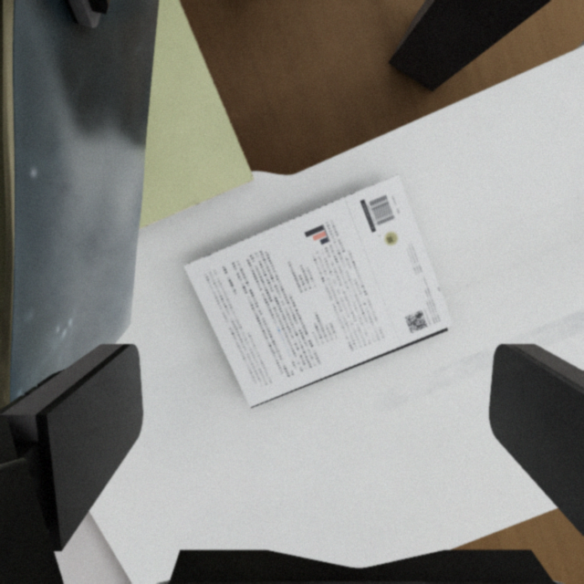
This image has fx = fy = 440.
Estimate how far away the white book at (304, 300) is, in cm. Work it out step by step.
Real size ~ 25.6 cm
Edge pixels: (217, 337), (426, 249)
Size in the image = sqrt((426 - 217)**2 + (337 - 249)**2) = 227 px
Depth = focal length * real size / size in the image = 440 * 25.6 / 227 = 49.6 cm
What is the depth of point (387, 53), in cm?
115.6
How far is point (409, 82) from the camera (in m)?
1.171
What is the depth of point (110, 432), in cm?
8.4
